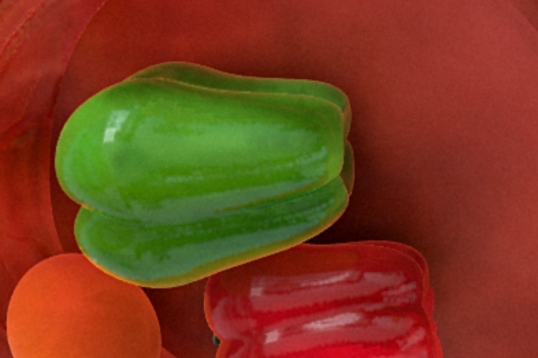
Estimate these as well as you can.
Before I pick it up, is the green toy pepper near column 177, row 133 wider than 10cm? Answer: Nope.
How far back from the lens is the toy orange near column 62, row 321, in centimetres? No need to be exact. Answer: Around 18cm.
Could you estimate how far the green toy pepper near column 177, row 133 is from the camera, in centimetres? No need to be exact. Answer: 11cm.
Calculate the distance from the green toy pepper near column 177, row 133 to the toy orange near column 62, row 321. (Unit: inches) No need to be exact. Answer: Just about 5in.
